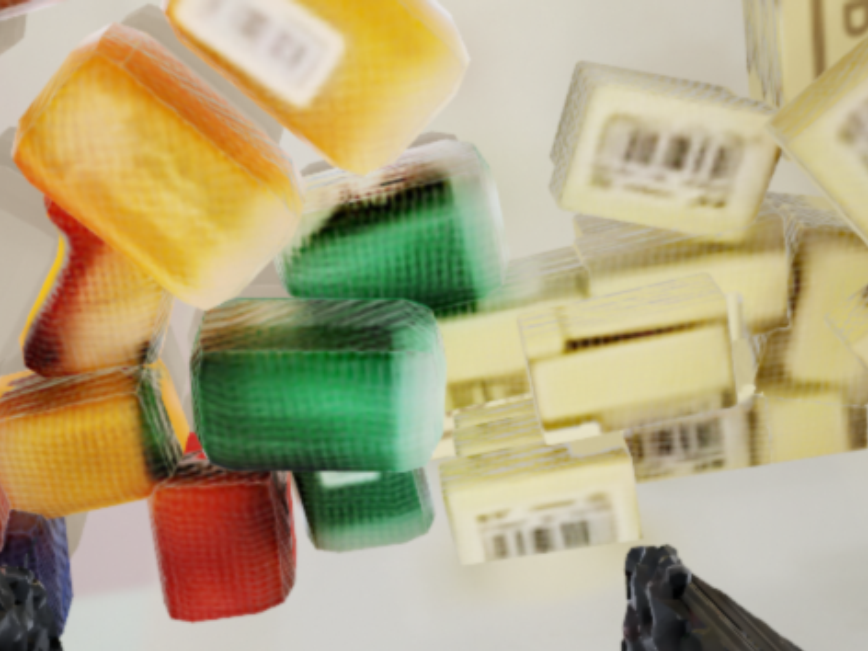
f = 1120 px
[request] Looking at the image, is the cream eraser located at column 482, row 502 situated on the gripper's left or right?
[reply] Right
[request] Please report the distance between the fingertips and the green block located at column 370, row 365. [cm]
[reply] 6.4 cm
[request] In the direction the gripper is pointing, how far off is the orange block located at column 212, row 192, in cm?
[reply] 6.4 cm
